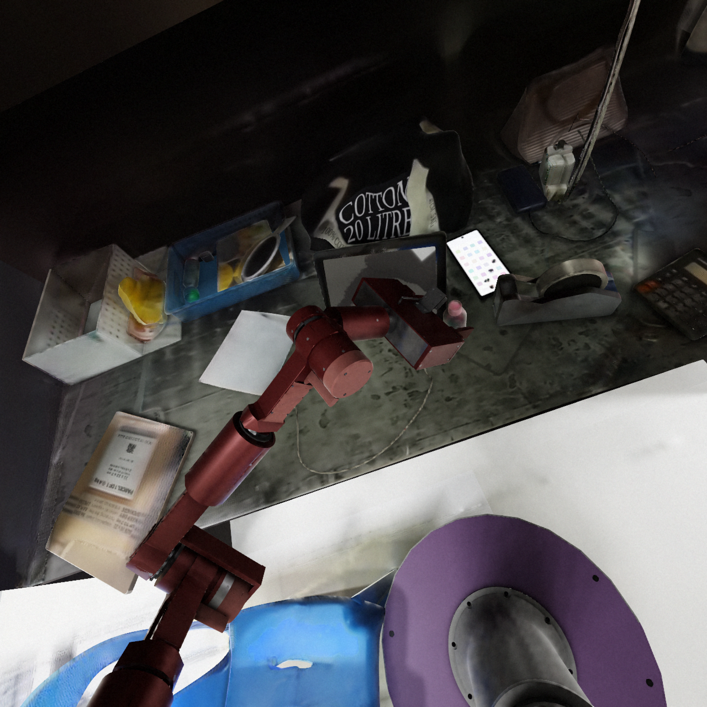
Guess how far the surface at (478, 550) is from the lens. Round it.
about 84cm
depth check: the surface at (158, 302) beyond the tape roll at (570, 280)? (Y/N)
Y
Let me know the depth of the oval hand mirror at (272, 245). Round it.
about 82cm
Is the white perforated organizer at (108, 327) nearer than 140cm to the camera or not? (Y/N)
Y
